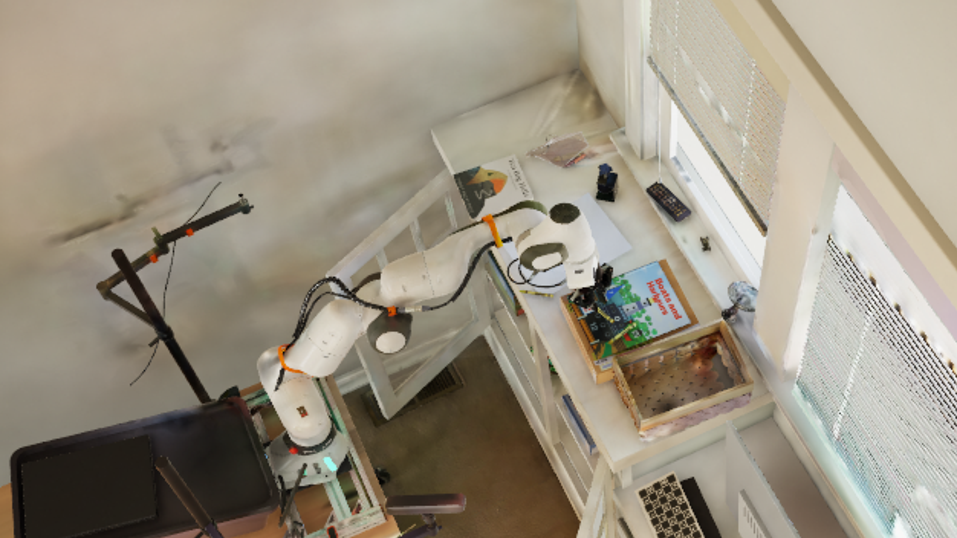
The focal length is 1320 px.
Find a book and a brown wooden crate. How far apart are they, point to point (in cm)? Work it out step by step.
Book: pixel (641, 285), depth ≈ 335.8 cm
Brown wooden crate: pixel (713, 382), depth ≈ 328.0 cm
Gap in the image plane ≈ 30.7 cm
Depth gap = 335.8 - 328.0 = 7.8 cm
Distance = sqrt(gap in the image plane^2 + depth gap^2) = sqrt(30.7^2 + 7.8^2) = 31.7 cm
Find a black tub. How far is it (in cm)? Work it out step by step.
Pixel: (219, 430)
Opposite edges: (12, 511), (264, 449)
Apparent size = sqrt((264 - 12)^2 + (511 - 449)^2) = 260 px
Real size ≈ 63.5 cm
Depth = focal length * real size / apparent size = 1320 * 63.5 / 260 = 322.4 cm
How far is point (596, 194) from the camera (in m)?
3.564
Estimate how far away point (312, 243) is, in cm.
388.9
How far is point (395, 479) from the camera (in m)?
4.405
